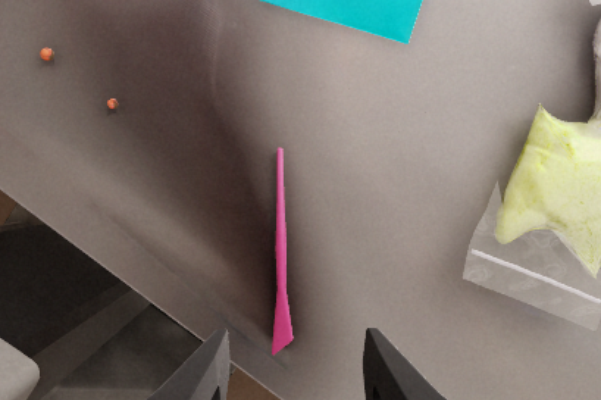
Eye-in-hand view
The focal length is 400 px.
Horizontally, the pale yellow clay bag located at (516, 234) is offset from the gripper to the right.
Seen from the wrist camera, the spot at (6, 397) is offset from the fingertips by 14.6 centimeters left.
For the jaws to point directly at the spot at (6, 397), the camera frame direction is down.
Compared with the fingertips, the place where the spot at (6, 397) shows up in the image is lower.
